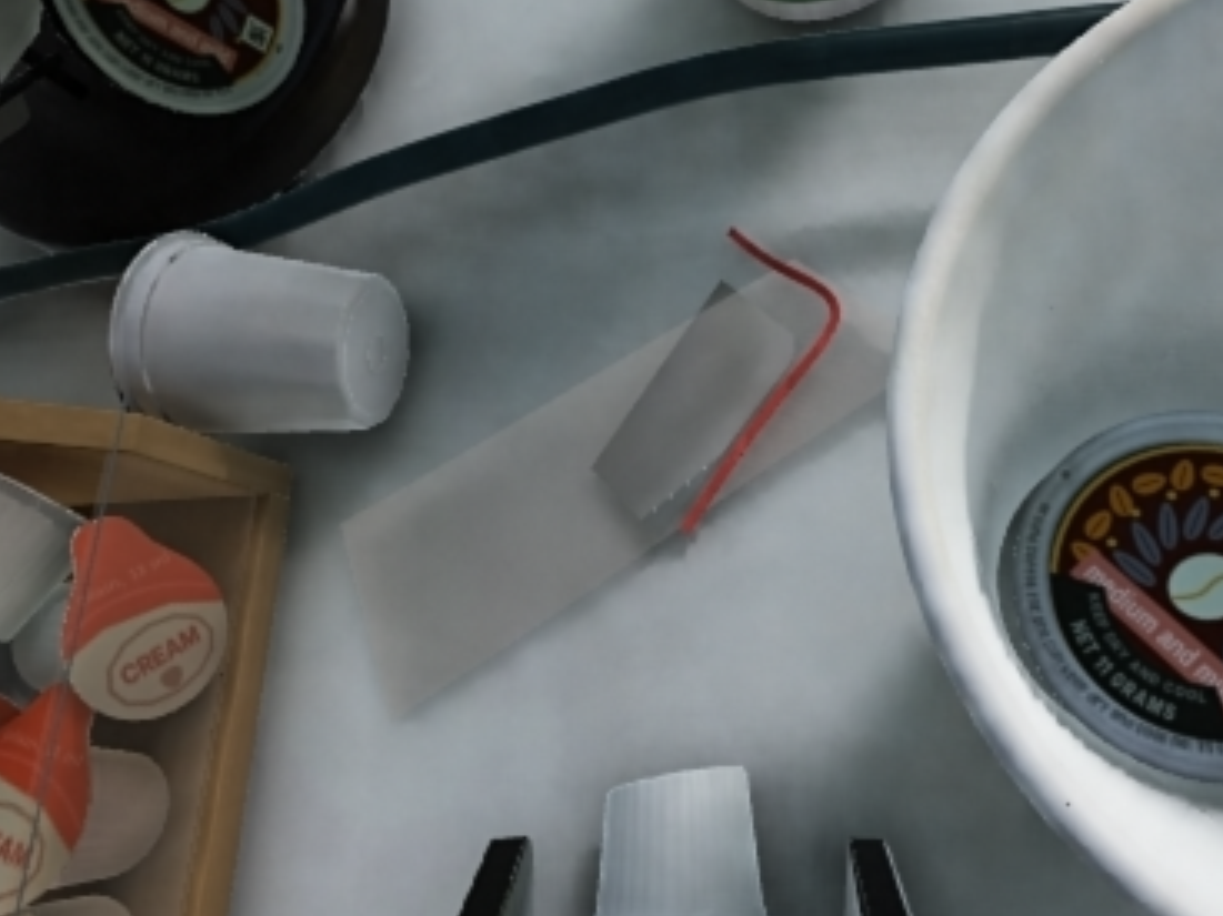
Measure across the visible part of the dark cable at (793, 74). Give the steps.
True span ~ 18.5 cm
Endpoints: (267, 200), (1093, 3)
Span in pixels = sqrt((1093 - 267)**2 + (200 - 3)**2) = 849 px
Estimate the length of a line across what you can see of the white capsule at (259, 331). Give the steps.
True span ~ 4.0 cm
Endpoints: (236, 432), (278, 256)
Span in pixels = sqrt((278 - 236)**2 + (432 - 256)**2) = 181 px
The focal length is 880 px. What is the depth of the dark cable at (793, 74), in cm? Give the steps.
Depth = focal length * true span / span in pixels = 880 * 18.5 / 849 = 19.2 cm
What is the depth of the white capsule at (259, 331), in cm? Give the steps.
Depth = focal length * true span / span in pixels = 880 * 4.0 / 181 = 19.4 cm
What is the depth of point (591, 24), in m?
0.238
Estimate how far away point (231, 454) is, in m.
0.200
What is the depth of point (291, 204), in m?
0.207
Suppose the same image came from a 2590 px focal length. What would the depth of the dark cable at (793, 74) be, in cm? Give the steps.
Depth = focal length * true span / span in pixels = 2590 * 18.5 / 849 = 56.4 cm
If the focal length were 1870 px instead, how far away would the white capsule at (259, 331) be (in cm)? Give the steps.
Depth = focal length * true span / span in pixels = 1870 * 4.0 / 181 = 41.3 cm
